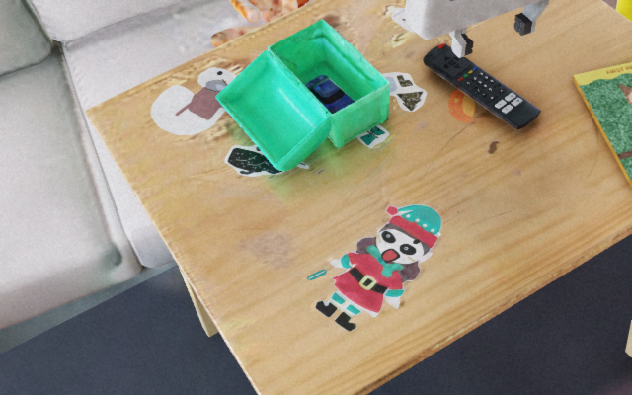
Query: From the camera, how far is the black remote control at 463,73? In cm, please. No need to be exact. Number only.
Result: 102
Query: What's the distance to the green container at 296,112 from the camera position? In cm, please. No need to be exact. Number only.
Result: 100
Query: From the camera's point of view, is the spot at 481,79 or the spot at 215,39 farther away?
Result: spot at 215,39
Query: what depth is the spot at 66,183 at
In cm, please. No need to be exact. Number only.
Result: 173
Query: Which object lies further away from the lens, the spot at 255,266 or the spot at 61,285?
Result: spot at 61,285
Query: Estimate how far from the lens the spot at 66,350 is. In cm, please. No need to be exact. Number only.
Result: 144
